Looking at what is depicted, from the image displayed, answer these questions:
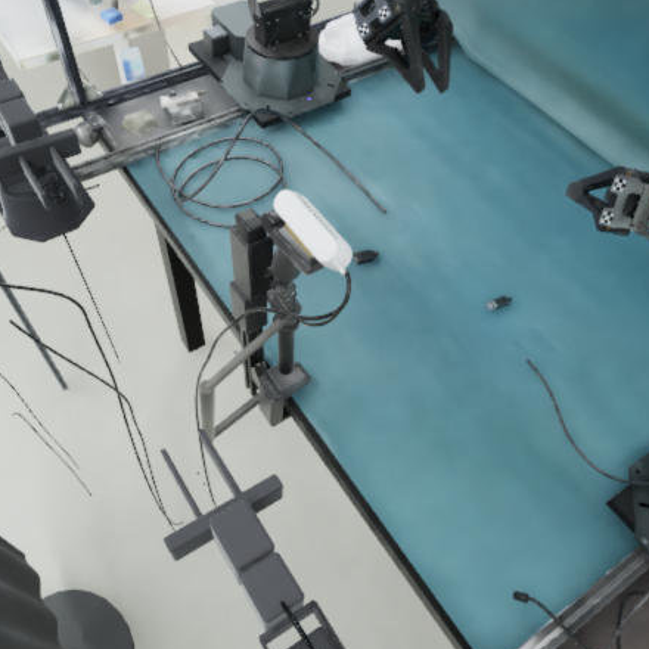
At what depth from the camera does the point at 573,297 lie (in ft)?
2.848

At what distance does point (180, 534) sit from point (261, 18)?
2.766 feet

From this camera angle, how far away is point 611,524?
674 millimetres

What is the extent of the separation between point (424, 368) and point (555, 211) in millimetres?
383

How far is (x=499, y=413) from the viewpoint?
74.7 cm

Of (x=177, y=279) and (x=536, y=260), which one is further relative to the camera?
(x=177, y=279)

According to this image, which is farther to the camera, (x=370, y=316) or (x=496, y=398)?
(x=370, y=316)

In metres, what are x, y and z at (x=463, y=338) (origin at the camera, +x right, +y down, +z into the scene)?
(0.188, 0.020, 0.811)

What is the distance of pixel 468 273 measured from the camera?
880mm

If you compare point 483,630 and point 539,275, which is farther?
point 539,275

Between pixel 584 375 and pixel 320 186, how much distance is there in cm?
48.4

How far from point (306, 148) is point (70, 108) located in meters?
0.409

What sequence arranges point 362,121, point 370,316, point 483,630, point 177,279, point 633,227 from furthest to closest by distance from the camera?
point 177,279
point 362,121
point 370,316
point 483,630
point 633,227

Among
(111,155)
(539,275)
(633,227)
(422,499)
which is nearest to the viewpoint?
(633,227)

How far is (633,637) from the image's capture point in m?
0.607

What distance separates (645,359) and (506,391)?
0.205 metres

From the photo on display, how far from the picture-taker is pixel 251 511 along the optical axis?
381 mm

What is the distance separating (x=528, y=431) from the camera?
0.736 meters

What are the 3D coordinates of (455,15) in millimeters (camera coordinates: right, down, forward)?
(254, -604, 1216)

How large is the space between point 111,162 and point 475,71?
71.0 centimetres

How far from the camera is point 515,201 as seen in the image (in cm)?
97.7

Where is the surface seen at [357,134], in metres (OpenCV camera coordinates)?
(0.056, -0.326, 1.049)

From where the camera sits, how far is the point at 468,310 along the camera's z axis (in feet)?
2.756
